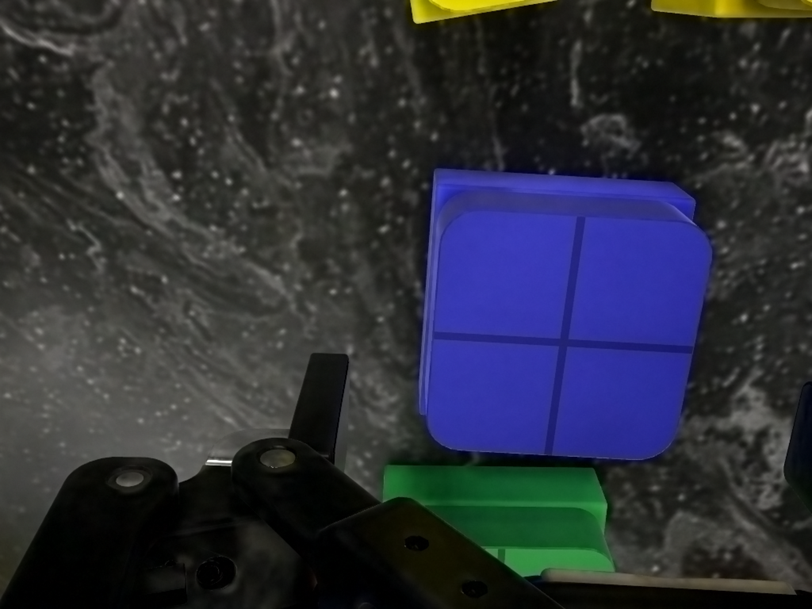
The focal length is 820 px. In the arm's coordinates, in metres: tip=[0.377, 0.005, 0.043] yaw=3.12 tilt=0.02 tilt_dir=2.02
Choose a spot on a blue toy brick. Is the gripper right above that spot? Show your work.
Blue toy brick: at (590, 278)
Spot straight below the gripper: (544, 344)
Gap right in the image ≈ 0.008 m
Gap up in the image ≈ 0.017 m
Image right, in the arm's axes = (cos(yaw), sin(yaw)) = (cos(3.12), sin(3.12)) = (-1.000, 0.022)
Image up, in the arm's axes = (-sin(yaw), cos(yaw)) = (-0.022, -1.000)
Move = gap right × image right + gap up × image up = 0.008 × (-1.000, 0.022) + 0.017 × (-0.022, -1.000) = (-0.008, -0.017) m
Target = tip + move = (0.377, 0.005) + (-0.008, -0.017) = (0.369, -0.012) m
Length of the move = √((-0.008)² + (-0.017)²) = 0.019 m
Lined up (within 0.02 m)? 0.019 < 0.02, so yes
